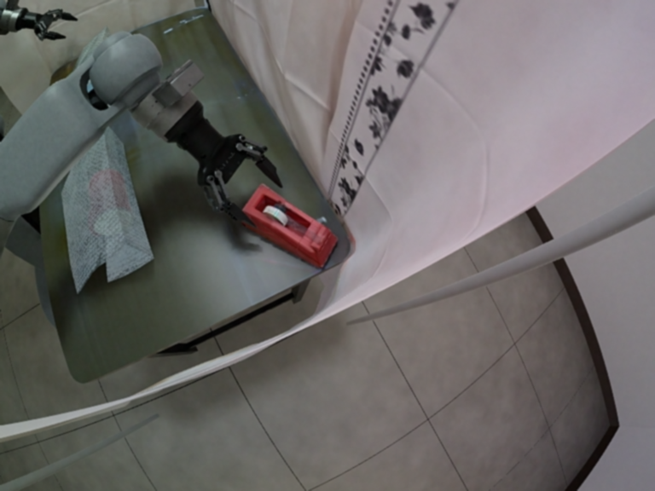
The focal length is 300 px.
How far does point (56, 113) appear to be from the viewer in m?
0.21

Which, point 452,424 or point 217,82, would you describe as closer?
point 217,82

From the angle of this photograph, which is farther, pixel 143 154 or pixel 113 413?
pixel 113 413

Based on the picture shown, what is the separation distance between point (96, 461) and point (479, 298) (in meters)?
2.05

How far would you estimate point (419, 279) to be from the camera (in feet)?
4.36

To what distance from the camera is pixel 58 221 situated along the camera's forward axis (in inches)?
17.65

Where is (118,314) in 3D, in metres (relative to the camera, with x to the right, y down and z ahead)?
(-0.368, 0.123, 0.423)

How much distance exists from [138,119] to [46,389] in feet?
5.05

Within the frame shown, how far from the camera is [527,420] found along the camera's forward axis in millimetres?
1164

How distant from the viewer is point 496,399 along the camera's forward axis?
1.19 meters

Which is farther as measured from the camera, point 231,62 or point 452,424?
point 452,424

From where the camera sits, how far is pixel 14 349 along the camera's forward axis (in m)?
0.86

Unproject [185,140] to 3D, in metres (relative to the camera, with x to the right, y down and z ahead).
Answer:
(-0.180, -0.133, 0.329)

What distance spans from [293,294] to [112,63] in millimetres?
912

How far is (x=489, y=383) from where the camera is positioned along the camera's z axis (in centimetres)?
121.1

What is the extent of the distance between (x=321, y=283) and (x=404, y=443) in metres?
0.82

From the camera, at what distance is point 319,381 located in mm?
1121
